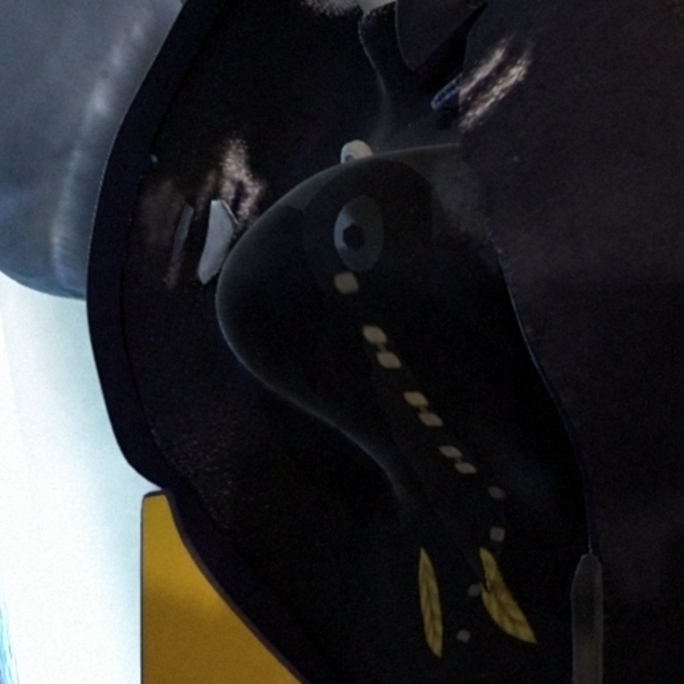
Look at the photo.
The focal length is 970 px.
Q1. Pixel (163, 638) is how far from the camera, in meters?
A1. 0.257

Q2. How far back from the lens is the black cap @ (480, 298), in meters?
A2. 0.164

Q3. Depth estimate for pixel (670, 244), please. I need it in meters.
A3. 0.141

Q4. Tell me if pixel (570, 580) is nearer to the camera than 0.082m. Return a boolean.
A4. false

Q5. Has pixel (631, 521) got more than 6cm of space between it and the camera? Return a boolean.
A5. true

